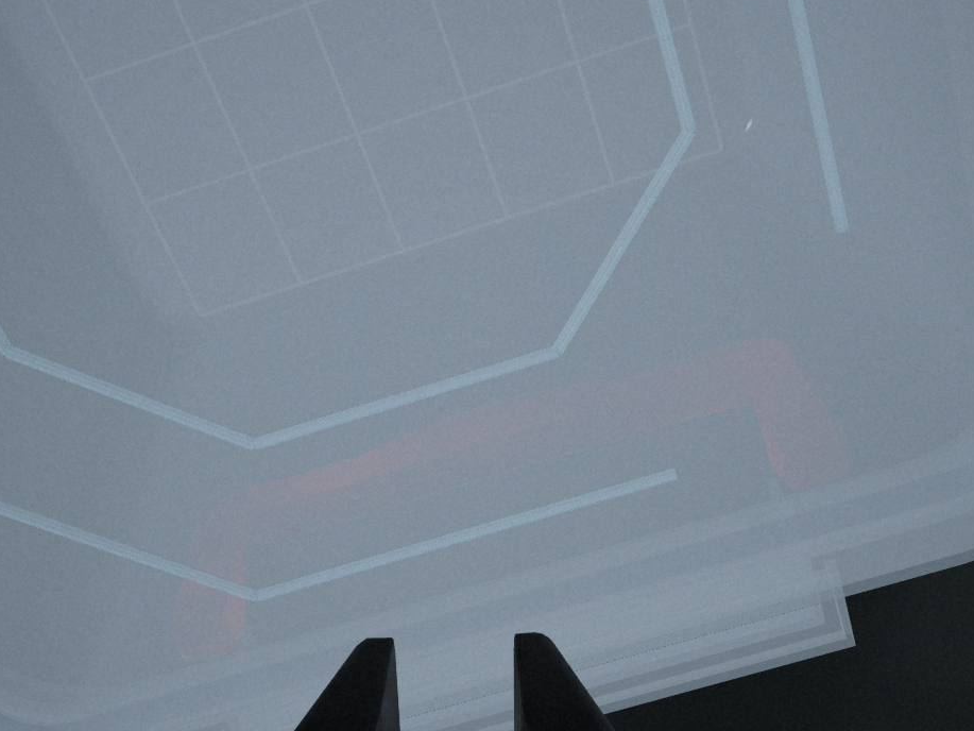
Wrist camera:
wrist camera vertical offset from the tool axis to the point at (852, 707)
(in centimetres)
down 11.8 cm

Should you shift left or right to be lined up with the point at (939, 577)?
right

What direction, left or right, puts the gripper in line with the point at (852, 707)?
right

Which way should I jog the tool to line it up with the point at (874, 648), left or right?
right

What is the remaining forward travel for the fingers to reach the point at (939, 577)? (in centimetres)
11.9 cm

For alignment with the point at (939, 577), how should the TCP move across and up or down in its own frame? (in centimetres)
right 10.3 cm; down 8.0 cm

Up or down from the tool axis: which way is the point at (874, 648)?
down

